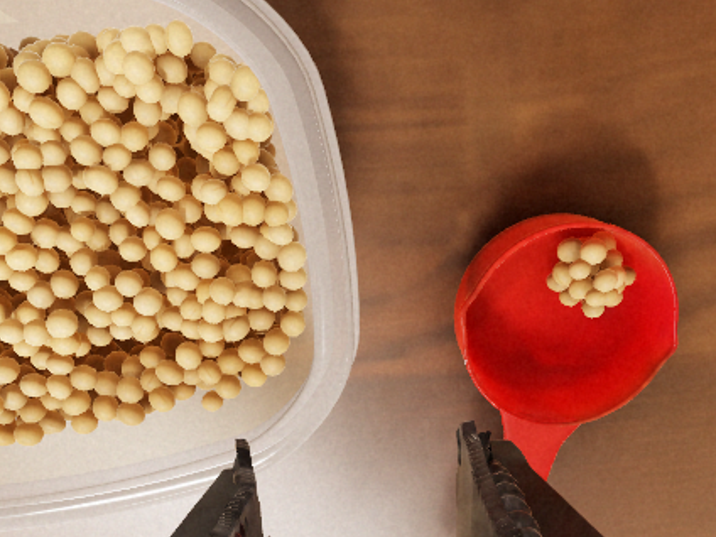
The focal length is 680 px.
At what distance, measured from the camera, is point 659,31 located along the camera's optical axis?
20.9 cm

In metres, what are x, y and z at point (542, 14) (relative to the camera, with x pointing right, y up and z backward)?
(0.053, 0.072, -0.206)

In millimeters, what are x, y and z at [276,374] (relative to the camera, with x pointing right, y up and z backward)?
(-21, -28, -175)

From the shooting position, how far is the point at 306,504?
247 millimetres

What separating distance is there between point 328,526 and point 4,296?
144mm

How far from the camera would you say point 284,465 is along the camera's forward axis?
0.242m

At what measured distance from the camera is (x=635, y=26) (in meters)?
0.208

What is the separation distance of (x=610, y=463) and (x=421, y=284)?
10.3 centimetres

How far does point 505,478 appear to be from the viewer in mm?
72

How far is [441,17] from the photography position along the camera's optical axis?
0.204 m

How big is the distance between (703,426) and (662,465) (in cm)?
2.1

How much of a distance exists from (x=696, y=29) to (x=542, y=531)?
0.192m

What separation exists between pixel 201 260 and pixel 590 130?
0.414 feet

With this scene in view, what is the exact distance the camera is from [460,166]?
8.51 inches

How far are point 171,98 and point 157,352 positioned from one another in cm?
6.3

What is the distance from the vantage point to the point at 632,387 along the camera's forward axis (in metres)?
0.210

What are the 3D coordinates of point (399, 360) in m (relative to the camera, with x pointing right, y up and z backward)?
(0.014, -0.033, -0.233)

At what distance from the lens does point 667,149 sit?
0.219 metres
